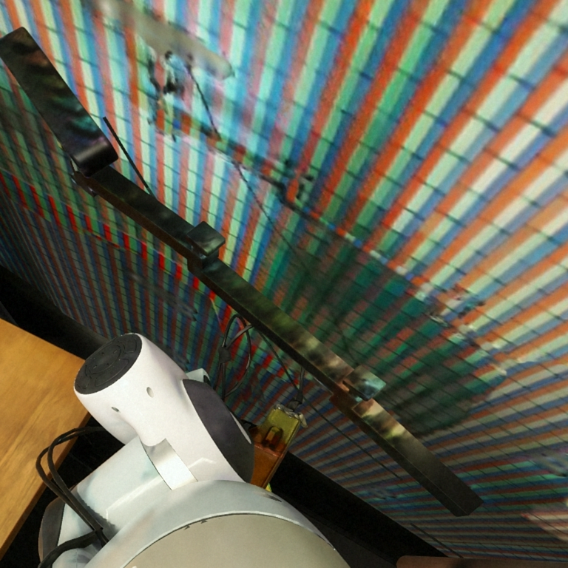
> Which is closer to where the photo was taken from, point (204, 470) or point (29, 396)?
Of point (204, 470) and point (29, 396), the lower depth value goes to point (204, 470).
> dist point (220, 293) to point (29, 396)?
The actual distance between point (220, 293) and point (29, 396) is close to 13.7 inches.
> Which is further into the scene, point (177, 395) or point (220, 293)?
Between point (177, 395) and point (220, 293), the more distant from the lens is point (220, 293).
